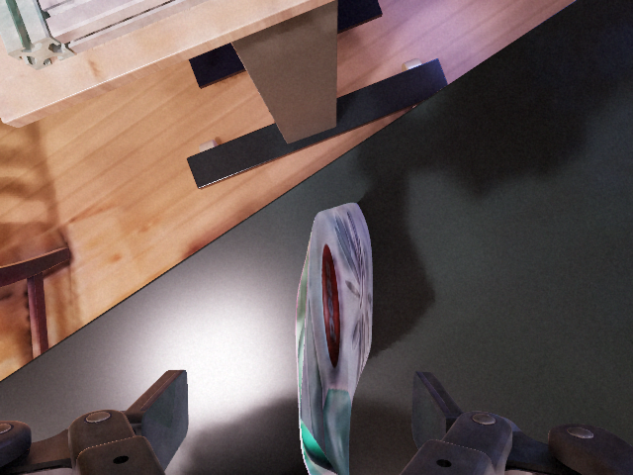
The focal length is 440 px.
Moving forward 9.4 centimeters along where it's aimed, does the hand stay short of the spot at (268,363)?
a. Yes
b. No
a
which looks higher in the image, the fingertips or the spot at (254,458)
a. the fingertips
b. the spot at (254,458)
a
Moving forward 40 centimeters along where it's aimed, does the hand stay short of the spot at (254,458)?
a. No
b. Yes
a
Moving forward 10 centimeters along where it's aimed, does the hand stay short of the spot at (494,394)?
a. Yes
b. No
a
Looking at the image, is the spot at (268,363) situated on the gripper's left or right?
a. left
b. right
a
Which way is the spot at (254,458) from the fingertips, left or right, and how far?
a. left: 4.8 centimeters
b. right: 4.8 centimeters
a
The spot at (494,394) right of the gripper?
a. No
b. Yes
b
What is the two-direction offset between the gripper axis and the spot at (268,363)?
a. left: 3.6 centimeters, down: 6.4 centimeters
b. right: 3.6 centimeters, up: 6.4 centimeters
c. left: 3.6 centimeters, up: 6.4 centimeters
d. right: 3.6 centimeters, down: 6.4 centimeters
a
